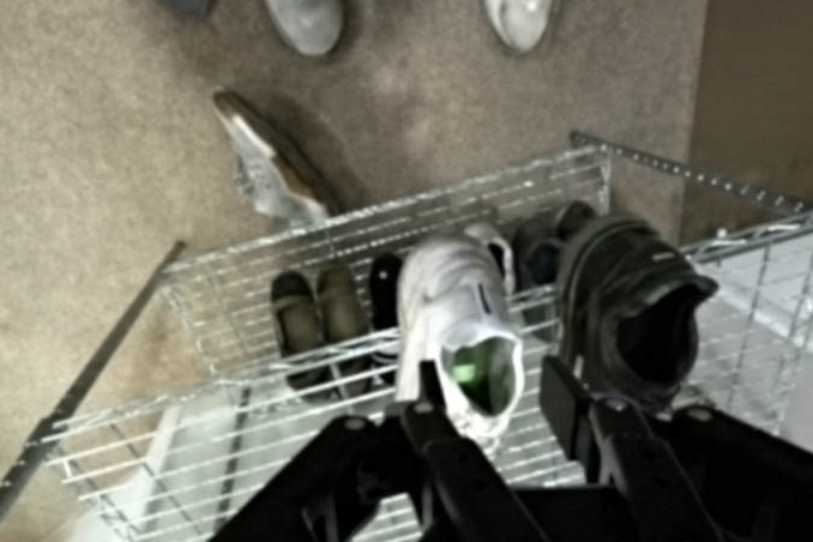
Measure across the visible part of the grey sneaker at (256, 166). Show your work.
Real size ≈ 13.5 cm
Edges: (235, 184), (290, 140)
Apparent size = sqrt((290 - 235)^2 + (184 - 140)^2) = 70 px
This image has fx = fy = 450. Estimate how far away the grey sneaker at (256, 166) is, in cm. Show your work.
Distance = focal length * real size / apparent size = 450 * 13.5 / 70 = 86.8 cm
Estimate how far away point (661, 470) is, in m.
0.086
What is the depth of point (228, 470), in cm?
88.7
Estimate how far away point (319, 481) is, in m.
0.095
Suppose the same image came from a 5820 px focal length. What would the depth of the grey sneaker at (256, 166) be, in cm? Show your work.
Distance = focal length * real size / apparent size = 5820 * 13.5 / 70 = 1122.4 cm
